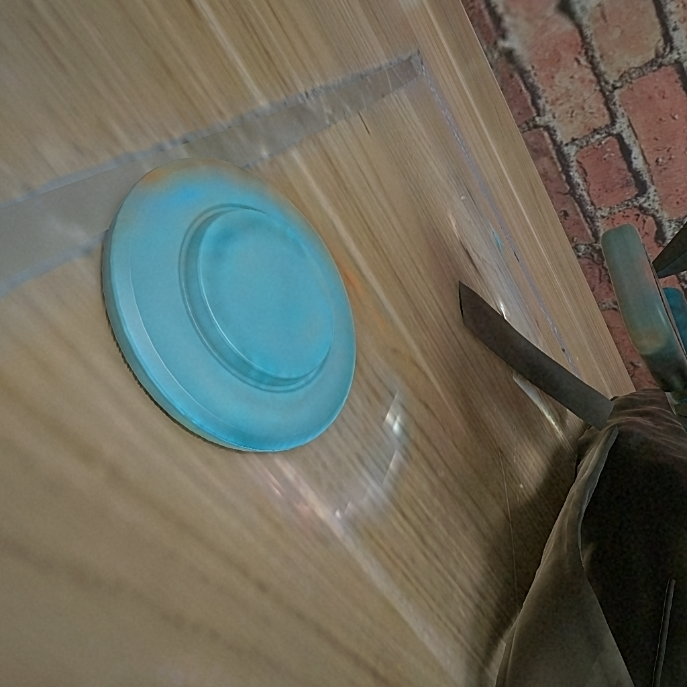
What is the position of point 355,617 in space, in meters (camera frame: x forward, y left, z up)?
(0.161, -0.004, -0.092)

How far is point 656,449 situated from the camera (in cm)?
32.1

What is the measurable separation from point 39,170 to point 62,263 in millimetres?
25

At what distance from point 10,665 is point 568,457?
39.5cm

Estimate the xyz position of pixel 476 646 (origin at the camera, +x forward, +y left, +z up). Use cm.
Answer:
(21.2, -5.8, -13.4)

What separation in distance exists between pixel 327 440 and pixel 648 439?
0.276 m

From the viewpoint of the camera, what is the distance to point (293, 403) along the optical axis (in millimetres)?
152

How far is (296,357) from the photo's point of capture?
0.499ft

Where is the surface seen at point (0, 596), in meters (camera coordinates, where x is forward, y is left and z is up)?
(0.091, 0.065, -0.048)

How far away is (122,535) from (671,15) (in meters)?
0.680

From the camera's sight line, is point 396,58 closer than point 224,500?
No

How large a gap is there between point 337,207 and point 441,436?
0.123m

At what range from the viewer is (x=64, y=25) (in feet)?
0.451

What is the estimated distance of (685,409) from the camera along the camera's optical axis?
0.223 metres

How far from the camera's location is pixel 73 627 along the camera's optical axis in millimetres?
99

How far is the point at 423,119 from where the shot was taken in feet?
1.156

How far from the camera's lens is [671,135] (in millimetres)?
565

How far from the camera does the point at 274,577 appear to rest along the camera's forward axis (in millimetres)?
140

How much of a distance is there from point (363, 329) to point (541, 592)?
0.470ft

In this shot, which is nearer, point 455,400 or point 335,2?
point 455,400

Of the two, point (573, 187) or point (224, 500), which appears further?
point (573, 187)

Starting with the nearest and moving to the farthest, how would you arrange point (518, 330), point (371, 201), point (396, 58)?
point (371, 201) < point (396, 58) < point (518, 330)

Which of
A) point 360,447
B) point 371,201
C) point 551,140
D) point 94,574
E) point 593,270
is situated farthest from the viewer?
point 593,270
